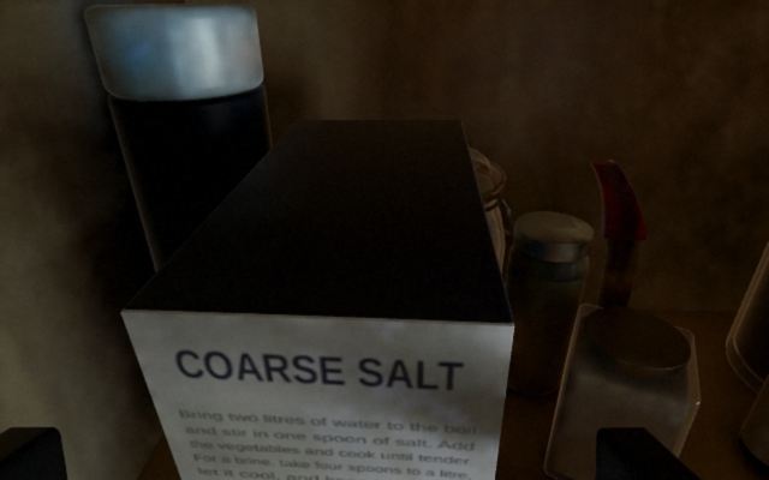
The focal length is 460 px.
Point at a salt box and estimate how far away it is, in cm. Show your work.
Position in the image: (365, 311)
Endpoints: (129, 300), (508, 300)
Apparent size = 508 - 129 = 379 px
True size ≈ 6.9 cm
Distance from the camera = focal length × true size / apparent size = 460 × 6.9 / 379 = 8.4 cm
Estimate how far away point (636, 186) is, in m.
0.306
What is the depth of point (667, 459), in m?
0.063
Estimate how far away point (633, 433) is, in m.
0.070
